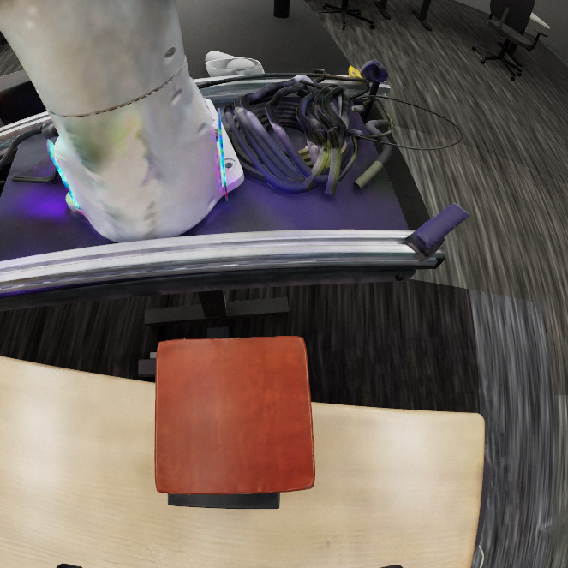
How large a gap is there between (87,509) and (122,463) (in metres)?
0.05

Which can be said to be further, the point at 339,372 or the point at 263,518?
the point at 339,372

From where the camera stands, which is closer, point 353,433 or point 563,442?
point 353,433

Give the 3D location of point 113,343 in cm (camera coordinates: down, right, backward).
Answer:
(22.3, -66.7, -125.2)

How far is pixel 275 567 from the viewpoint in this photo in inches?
8.05

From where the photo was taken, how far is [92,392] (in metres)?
0.25

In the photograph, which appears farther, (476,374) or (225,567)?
(476,374)

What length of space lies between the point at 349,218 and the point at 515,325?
5.195 ft

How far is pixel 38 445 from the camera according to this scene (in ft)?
0.73

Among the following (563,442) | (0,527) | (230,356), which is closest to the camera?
(230,356)

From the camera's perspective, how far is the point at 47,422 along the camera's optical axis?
0.761 feet

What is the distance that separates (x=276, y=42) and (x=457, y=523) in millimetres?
755

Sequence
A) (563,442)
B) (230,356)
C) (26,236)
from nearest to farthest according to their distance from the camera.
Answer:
(230,356) → (26,236) → (563,442)

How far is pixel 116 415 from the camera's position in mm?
244

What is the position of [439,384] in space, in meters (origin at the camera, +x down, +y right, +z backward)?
(0.385, 0.648, -1.312)

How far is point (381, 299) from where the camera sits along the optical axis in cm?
145.5

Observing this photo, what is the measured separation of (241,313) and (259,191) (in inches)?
36.91

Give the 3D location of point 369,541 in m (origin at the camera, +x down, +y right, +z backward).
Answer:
(0.198, 0.077, -0.220)

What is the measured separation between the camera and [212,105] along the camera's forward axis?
38.4 centimetres

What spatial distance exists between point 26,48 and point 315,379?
1.27 meters

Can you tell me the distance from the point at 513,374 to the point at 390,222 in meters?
1.47

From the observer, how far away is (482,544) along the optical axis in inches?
40.01

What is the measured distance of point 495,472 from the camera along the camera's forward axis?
3.809ft
